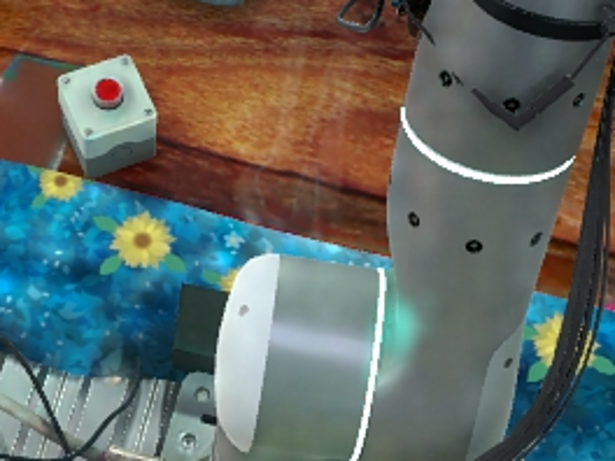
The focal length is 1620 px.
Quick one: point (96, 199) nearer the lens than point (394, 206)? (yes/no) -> No
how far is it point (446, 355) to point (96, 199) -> My estimate is 0.63 m.
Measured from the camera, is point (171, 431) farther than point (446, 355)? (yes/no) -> Yes
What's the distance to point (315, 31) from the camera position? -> Roughly 1.62 m.
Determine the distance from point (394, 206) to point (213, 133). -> They're about 0.65 m apart.
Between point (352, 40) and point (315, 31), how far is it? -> It's about 0.04 m.
